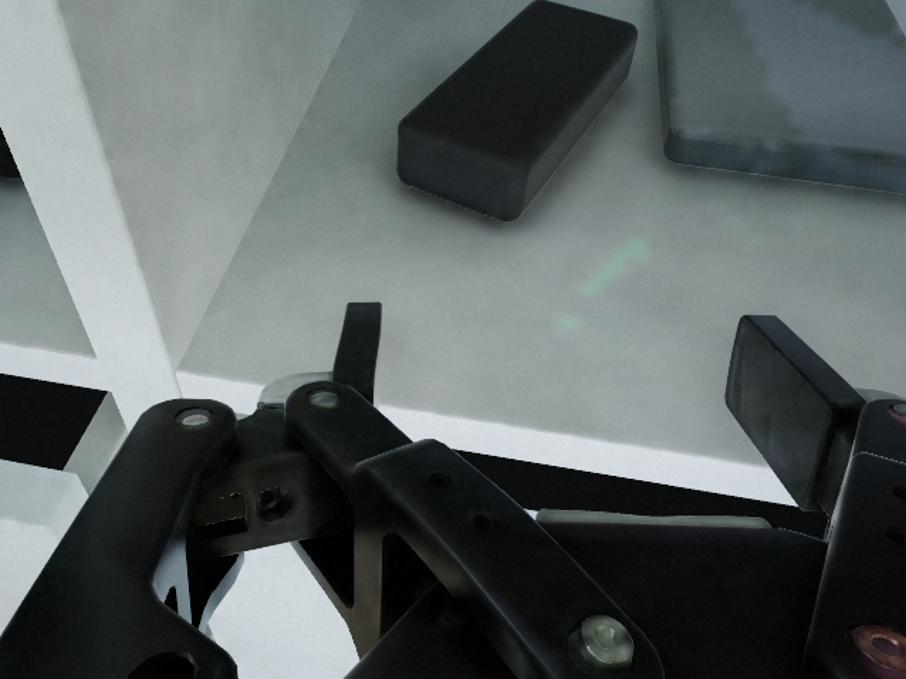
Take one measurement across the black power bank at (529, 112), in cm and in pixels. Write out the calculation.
Real size ≈ 4.8 cm
Endpoints: (464, 62), (574, 147)
Size in the image = √((574 − 464)² + (147 − 62)²) = 139 px
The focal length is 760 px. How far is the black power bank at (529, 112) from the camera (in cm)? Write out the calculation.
Depth = focal length × real size / size in the image = 760 × 4.8 / 139 = 26.2 cm
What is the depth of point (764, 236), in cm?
23.9
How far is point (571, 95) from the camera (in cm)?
24.9
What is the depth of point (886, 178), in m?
0.249
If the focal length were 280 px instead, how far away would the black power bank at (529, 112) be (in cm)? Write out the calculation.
Depth = focal length × real size / size in the image = 280 × 4.8 / 139 = 9.7 cm
